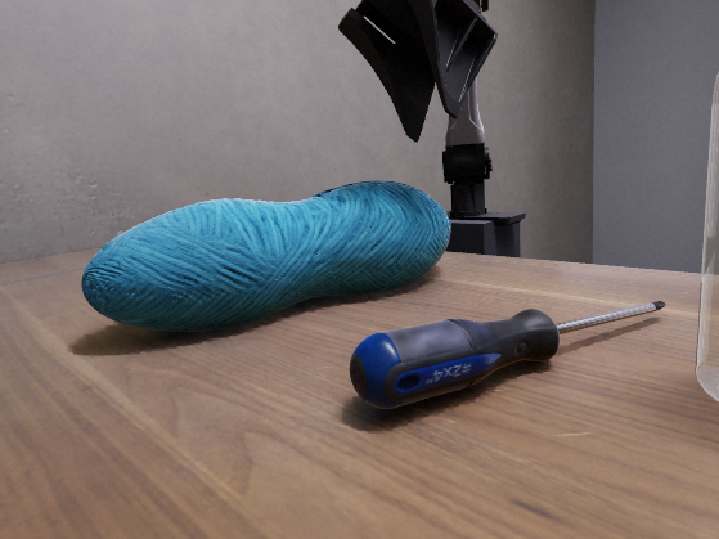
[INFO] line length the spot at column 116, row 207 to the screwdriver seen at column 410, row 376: 84.9 cm
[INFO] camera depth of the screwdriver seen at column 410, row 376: 19.9 cm
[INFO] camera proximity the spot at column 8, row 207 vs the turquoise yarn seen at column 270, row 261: the turquoise yarn seen at column 270, row 261
